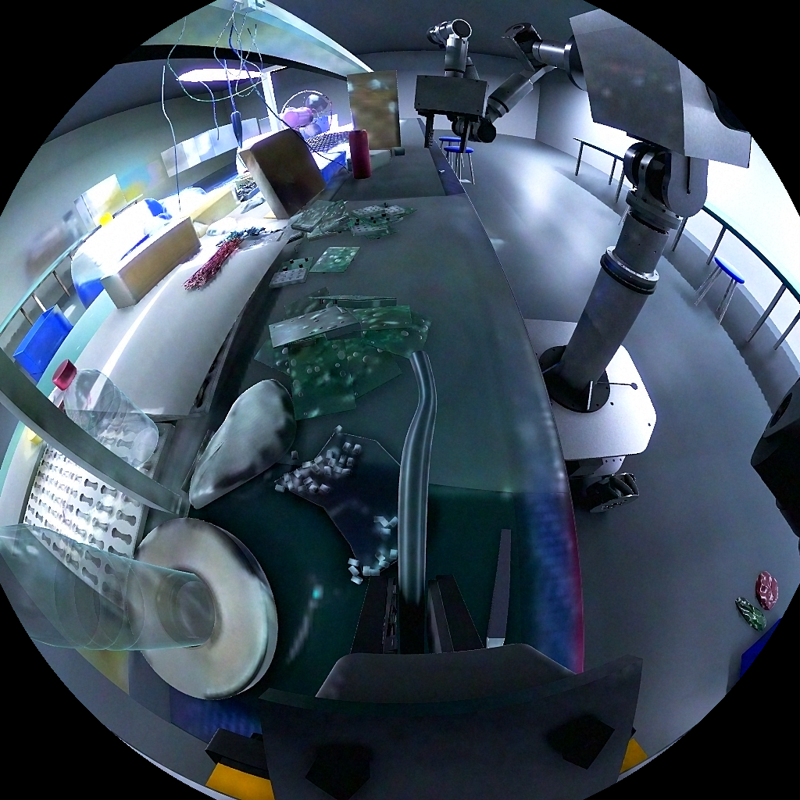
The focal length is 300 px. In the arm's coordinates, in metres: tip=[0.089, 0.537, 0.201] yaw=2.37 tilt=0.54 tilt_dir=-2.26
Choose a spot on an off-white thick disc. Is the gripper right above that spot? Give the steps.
Off-white thick disc: at (227, 659)
Spot straight below the gripper: (413, 595)
Gap right in the picture ~ -0.133 m
Gap up in the picture ~ -0.067 m
Picture right, in the arm's axes = (cos(yaw), sin(yaw)) = (cos(2.37), sin(2.37)) = (-0.717, 0.697)
Picture up, in the arm's axes = (-sin(yaw), cos(yaw)) = (-0.697, -0.717)
Move = gap right * picture right + gap up * picture up = -0.133 * (-0.717, 0.697) + (-0.067) * (-0.697, -0.717) = (0.142, -0.045) m
New position = tip + move = (0.089, 0.537) + (0.142, -0.045) = (0.231, 0.492) m
Distance to move = sqrt(0.142**2 + (-0.045)**2) = 0.149 m
Lined up (within 0.02 m)? 0.149 >= 0.02, so no
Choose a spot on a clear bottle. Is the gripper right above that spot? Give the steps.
Clear bottle: at (159, 601)
Spot straight below the gripper: (413, 595)
Gap right in the picture ~ -0.150 m
Gap up in the picture ~ -0.026 m
Picture right, in the arm's axes = (cos(yaw), sin(yaw)) = (cos(2.37), sin(2.37)) = (-0.717, 0.697)
Picture up, in the arm's axes = (-sin(yaw), cos(yaw)) = (-0.697, -0.717)
Move = gap right * picture right + gap up * picture up = -0.150 * (-0.717, 0.697) + (-0.026) * (-0.697, -0.717) = (0.126, -0.086) m
New position = tip + move = (0.089, 0.537) + (0.126, -0.086) = (0.215, 0.451) m
Distance to move = sqrt(0.126**2 + (-0.086)**2) = 0.153 m
Lined up (within 0.02 m)? 0.153 >= 0.02, so no
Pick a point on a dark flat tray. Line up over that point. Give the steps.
Dark flat tray: at (353, 463)
Spot straight below the gripper: (413, 595)
Gap right in the picture ~ -0.046 m
Gap up in the picture ~ 0.102 m
Picture right, in the arm's axes = (cos(yaw), sin(yaw)) = (cos(2.37), sin(2.37)) = (-0.717, 0.697)
Picture up, in the arm's axes = (-sin(yaw), cos(yaw)) = (-0.697, -0.717)
Move = gap right * picture right + gap up * picture up = -0.046 * (-0.717, 0.697) + 0.102 * (-0.697, -0.717) = (-0.038, -0.105) m
New position = tip + move = (0.089, 0.537) + (-0.038, -0.105) = (0.051, 0.432) m
Distance to move = sqrt((-0.038)**2 + (-0.105)**2) = 0.112 m
Lined up before the move (within 0.02 m)? 0.112 >= 0.02, so no
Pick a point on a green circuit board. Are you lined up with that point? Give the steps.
Green circuit board: at (376, 302)
Spot straight below the gripper: (413, 595)
Gap right in the picture ~ -0.028 m
Gap up in the picture ~ 0.246 m
Picture right, in the arm's axes = (cos(yaw), sin(yaw)) = (cos(2.37), sin(2.37)) = (-0.717, 0.697)
Picture up, in the arm's axes = (-sin(yaw), cos(yaw)) = (-0.697, -0.717)
Move = gap right * picture right + gap up * picture up = -0.028 * (-0.717, 0.697) + 0.246 * (-0.697, -0.717) = (-0.151, -0.196) m
New position = tip + move = (0.089, 0.537) + (-0.151, -0.196) = (-0.062, 0.341) m
Distance to move = sqrt((-0.151)**2 + (-0.196)**2) = 0.247 m
Lined up (within 0.02 m)? 0.247 >= 0.02, so no
